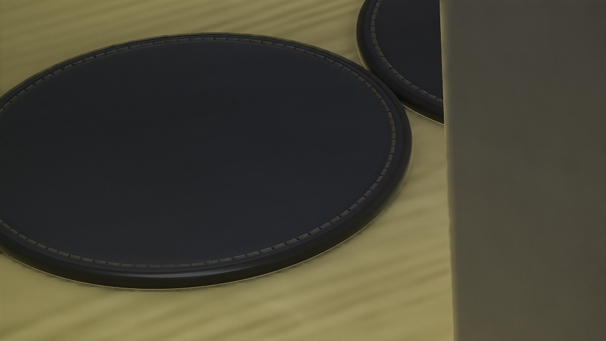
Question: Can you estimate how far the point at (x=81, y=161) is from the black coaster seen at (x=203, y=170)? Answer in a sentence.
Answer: The actual distance between the black coaster seen at (x=203, y=170) and the point at (x=81, y=161) is close to 3.2 cm.

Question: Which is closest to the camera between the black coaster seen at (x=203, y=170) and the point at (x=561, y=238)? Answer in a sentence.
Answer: Checking the black coaster seen at (x=203, y=170) against the point at (x=561, y=238), the one with less depth is the point at (x=561, y=238).

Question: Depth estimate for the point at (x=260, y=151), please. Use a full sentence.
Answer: The distance between the camera and the point at (x=260, y=151) comes out to 59.8 cm.

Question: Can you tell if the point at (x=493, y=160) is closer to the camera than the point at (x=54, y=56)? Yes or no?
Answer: yes

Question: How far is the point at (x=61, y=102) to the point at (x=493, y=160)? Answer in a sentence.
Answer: The straight-line distance between the point at (x=61, y=102) and the point at (x=493, y=160) is 35.1 cm.

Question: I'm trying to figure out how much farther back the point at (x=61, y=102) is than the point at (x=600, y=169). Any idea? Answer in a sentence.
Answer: The extra depth of the point at (x=61, y=102) over the point at (x=600, y=169) is 36.4 cm.

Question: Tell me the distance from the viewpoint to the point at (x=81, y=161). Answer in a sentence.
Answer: The estimated depth of the point at (x=81, y=161) from the camera is 59.9 cm.

